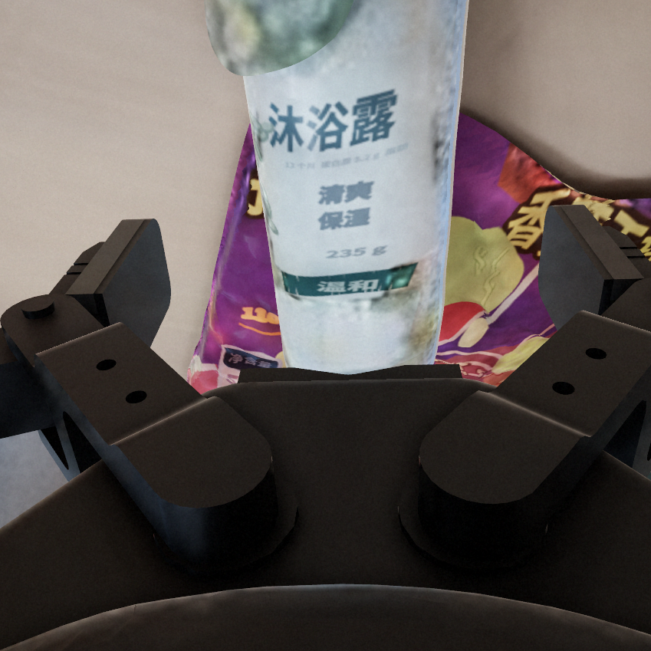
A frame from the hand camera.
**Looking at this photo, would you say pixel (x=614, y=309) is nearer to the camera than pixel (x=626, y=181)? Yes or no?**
Yes.

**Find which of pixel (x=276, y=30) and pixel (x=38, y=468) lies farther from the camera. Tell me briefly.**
The more distant is pixel (x=38, y=468).

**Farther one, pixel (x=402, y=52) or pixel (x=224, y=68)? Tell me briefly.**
Pixel (x=224, y=68) is the farther one.

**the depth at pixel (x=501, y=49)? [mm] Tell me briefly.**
Looks like 241 millimeters.

